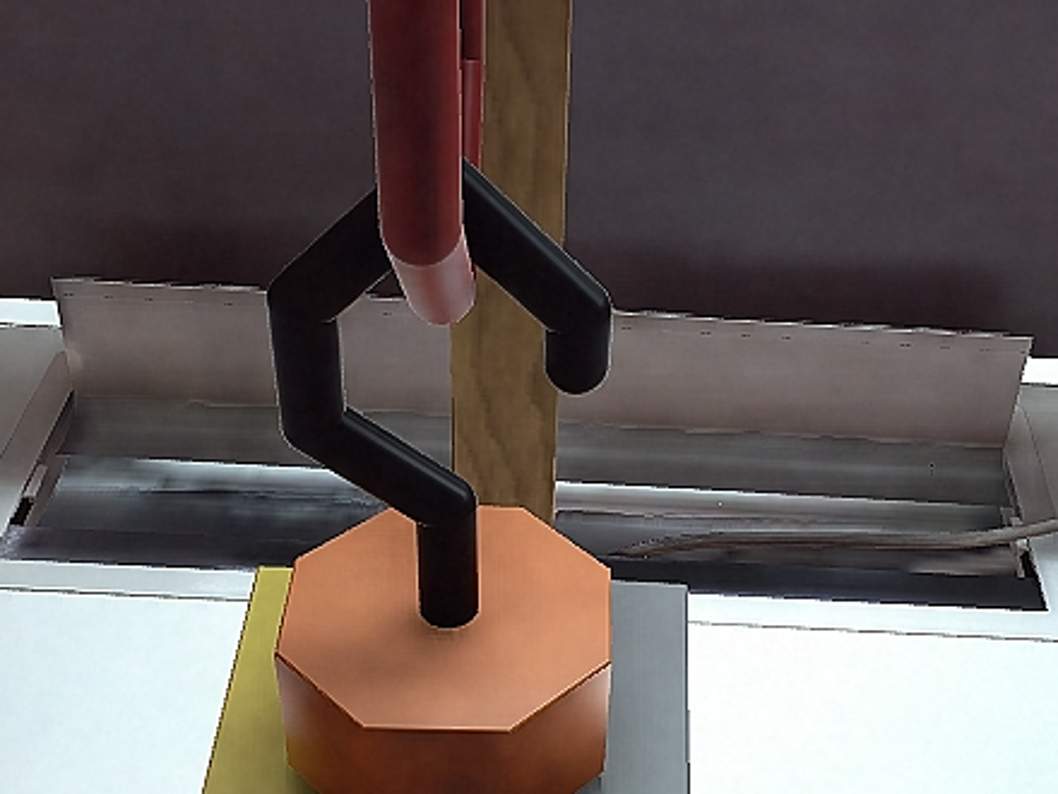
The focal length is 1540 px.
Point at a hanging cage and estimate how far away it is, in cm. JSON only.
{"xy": [371, 744], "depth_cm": 11.0}
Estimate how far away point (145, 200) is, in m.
0.591
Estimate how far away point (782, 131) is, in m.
0.573
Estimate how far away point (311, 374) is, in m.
0.102
